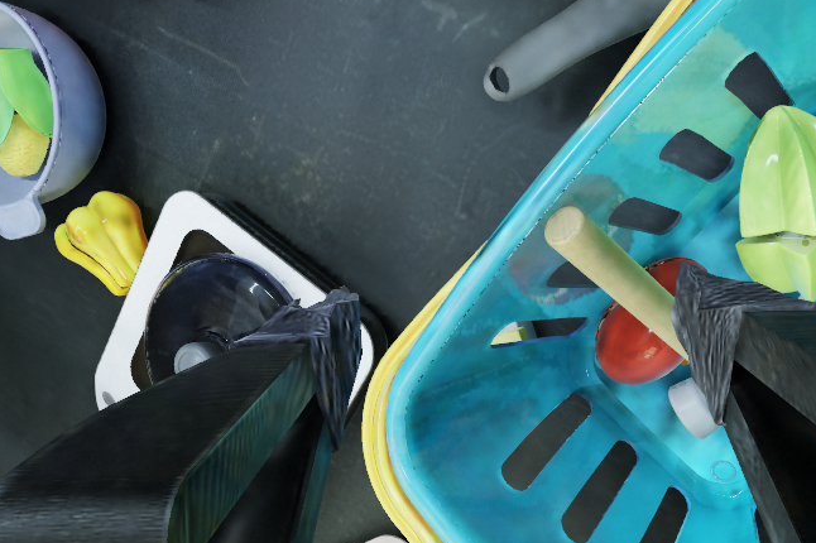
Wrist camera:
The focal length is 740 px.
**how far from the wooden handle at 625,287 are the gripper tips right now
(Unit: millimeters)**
111 millimetres

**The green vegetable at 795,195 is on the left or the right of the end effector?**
Right

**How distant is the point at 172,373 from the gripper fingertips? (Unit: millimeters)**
324 millimetres

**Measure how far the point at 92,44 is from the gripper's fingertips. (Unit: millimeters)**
427 millimetres

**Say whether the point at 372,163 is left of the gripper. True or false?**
True

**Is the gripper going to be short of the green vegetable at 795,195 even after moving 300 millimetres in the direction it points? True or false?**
False

